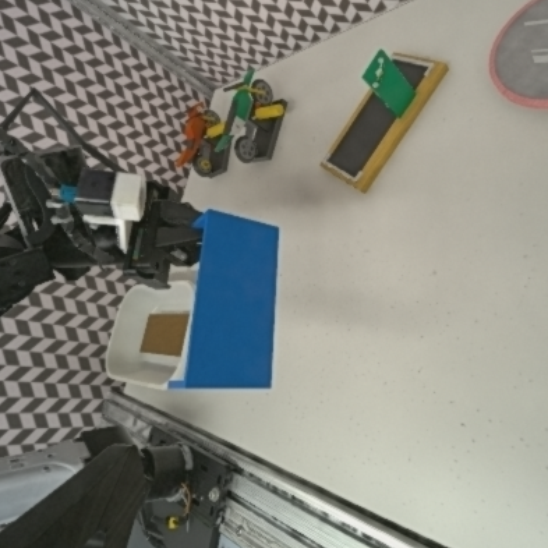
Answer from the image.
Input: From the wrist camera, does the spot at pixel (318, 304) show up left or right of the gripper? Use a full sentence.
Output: Aligning the TCP with the spot at pixel (318, 304) requires a shift to the left.
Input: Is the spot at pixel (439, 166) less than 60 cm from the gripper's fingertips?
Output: yes
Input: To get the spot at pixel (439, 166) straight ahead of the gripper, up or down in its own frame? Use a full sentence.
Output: In the gripper frame, the vertical direction toward the spot at pixel (439, 166) is down.
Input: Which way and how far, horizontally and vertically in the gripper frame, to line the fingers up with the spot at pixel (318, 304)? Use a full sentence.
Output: The alignment correction needed for the spot at pixel (318, 304) in the end effector's frame is 3.5 cm left and 21.2 cm down.
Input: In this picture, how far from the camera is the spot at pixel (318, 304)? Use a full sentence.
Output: The camera sees the spot at pixel (318, 304) at a depth of 52.7 cm.
